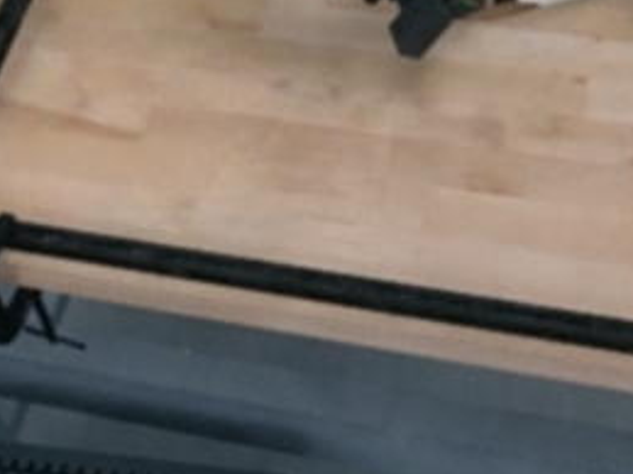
1. How far do you reckon the point at (213, 443) is from the point at (218, 282)? I need it in m. Leave out the unit.
0.89
2. How far do you reckon the point at (556, 389) is from the point at (609, 304)? I need it in m. Leave out the unit.
0.91
3. How far do you reckon the point at (441, 379) is from the point at (167, 406)? I need it in m. Leave out the unit.
0.67
4. I need to know if the point at (507, 428) is closer than 2 meters to the camera. Return a boolean.
true
5. Is the point at (609, 304) less than 2 meters from the camera? Return a boolean.
true
6. Check which of the point at (213, 443) and the point at (167, 406) is farther from the camera.
point at (213, 443)
7. Estimate the extra distance from the camera to the point at (556, 389) compared with the point at (218, 282). I need it in m. Leave out the unit.
0.87
8. Looking at this photo, what's the depth of the point at (441, 379)? I need it in m. Leave out the unit.
1.98
